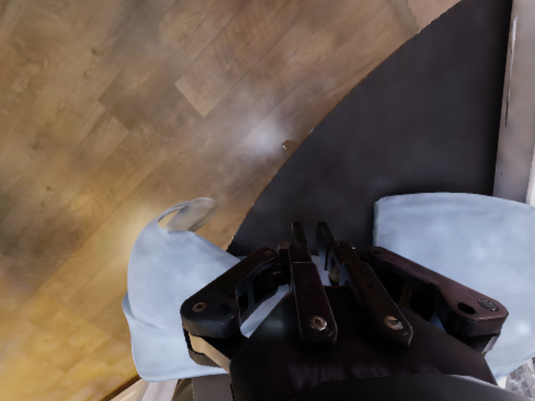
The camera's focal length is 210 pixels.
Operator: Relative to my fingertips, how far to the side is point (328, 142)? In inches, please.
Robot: Should be 0.6 inches right.
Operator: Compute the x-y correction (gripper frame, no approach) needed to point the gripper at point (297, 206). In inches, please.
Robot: Go 0.3 inches left and 0.6 inches up.
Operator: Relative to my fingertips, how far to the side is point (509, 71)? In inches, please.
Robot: Should be 5.3 inches right.
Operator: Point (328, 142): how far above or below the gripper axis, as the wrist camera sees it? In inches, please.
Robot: 2.7 inches up in the wrist view.
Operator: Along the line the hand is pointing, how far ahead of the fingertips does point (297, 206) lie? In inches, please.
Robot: About 0.9 inches.
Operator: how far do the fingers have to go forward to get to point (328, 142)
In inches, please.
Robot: Point (328, 142): 1.0 inches.
